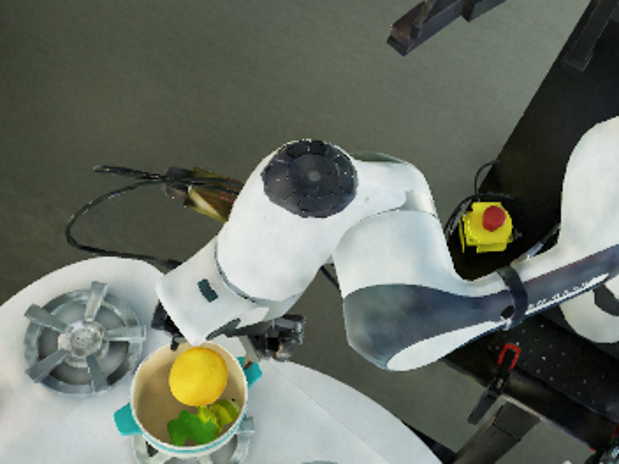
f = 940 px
closer one (the emergency stop button at (480, 231), the toy fruit): the toy fruit
grip width for the emergency stop button at (480, 231): 3.6 inches
the emergency stop button at (480, 231) → the toy fruit at (203, 371) length: 26.8 inches
